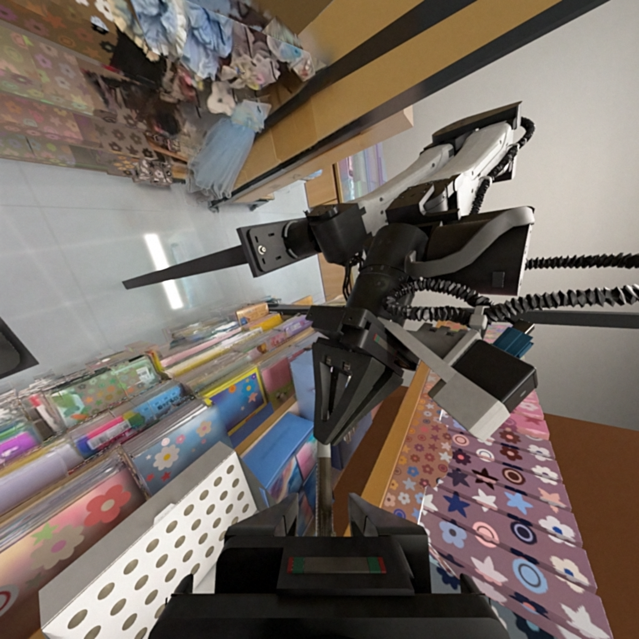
i need the depth for pixel (x=203, y=409)
In mm, please. Tell me briefly. -> 475 mm.
Looking at the image, does the blue box located at (x=260, y=457) sit to the right of the end effector? Yes or no? -> no
Project the fingertip-to-blue box located at (x=260, y=457) vector onto the approach axis: how long is it? In mm, please. Tell me briefly. -> Around 214 mm to go.
State whether pixel (x=224, y=430) appears left or right of the gripper. Tell me briefly. -> Left, as far as I can tell.
Determine the lateral and vertical displacement of the end effector required to align it with pixel (x=451, y=222) in the gripper frame. In mm, please. Tell me briefly. -> About 116 mm to the right and 222 mm up.
